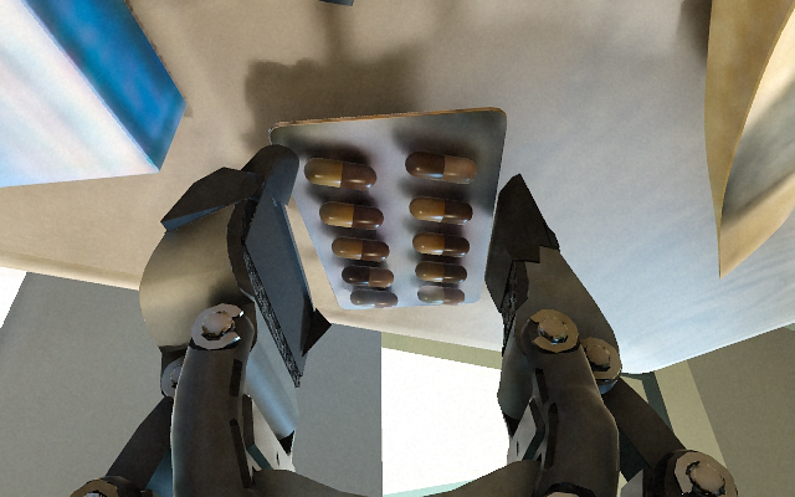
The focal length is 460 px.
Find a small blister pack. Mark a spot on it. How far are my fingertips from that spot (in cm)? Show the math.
Where the fingertips would meet: at (399, 201), depth ~ 13.1 cm
Small blister pack: at (389, 249), depth ~ 14.8 cm
Ahead = object depth - fingertip depth = 14.8 - 13.1 = 1.7 cm
Right of the fingertips ~ -0.3 cm
Down from the fingertips ~ 1.4 cm
Total distance = sqrt(ahead**2 + right**2 + down**2) = sqrt(1.7**2 + (-0.3)**2 + 1.4**2) = 2.2 cm
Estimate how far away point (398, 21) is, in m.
0.11
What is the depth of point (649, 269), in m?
0.22
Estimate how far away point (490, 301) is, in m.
0.25
